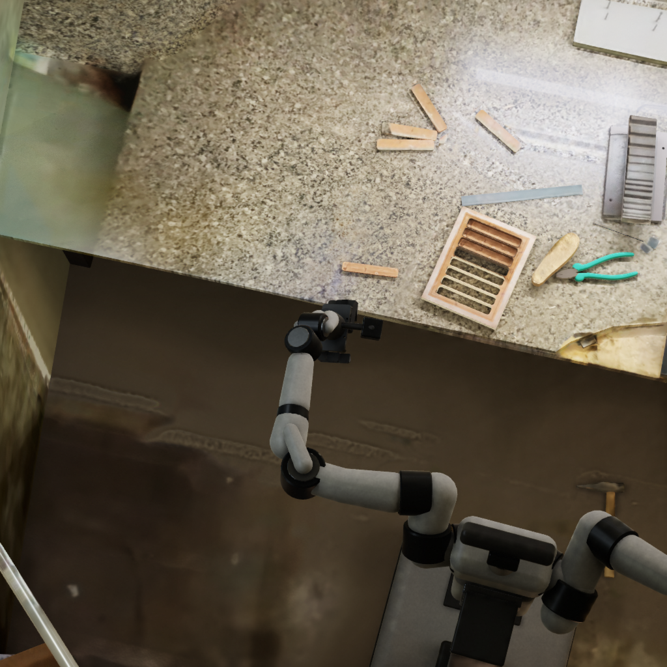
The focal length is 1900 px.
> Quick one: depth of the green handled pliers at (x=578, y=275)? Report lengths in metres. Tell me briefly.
Somewhere near 4.21 metres.
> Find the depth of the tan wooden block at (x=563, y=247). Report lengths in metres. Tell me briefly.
Estimated at 4.21 metres.
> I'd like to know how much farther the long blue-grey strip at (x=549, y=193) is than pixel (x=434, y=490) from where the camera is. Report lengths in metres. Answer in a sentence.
The long blue-grey strip at (x=549, y=193) sits 0.59 metres further back.
